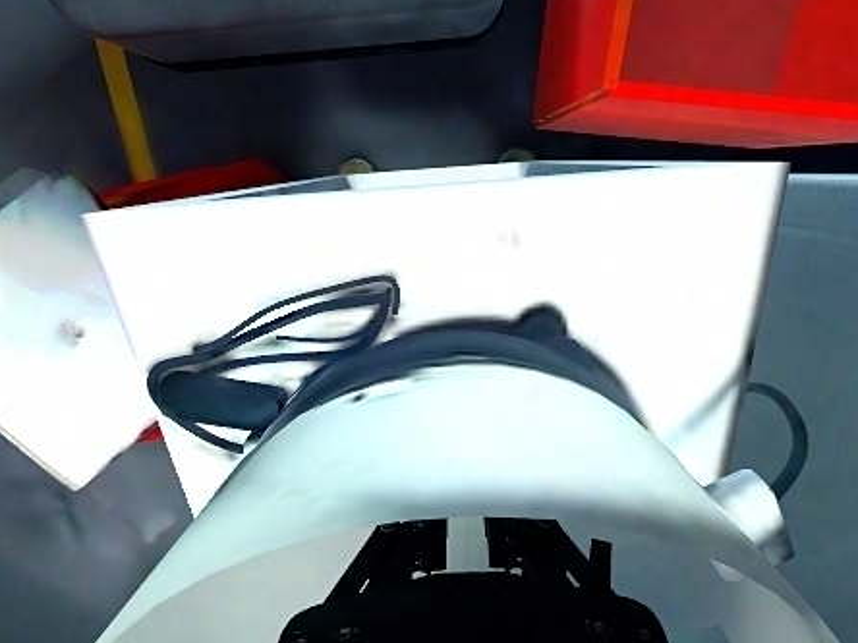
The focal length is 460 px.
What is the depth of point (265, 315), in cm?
24.8
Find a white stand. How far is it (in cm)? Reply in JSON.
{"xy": [683, 307], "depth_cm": 25.4}
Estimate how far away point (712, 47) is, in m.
0.164
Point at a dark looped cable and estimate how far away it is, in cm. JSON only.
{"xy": [234, 402], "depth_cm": 24.5}
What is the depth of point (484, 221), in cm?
23.3
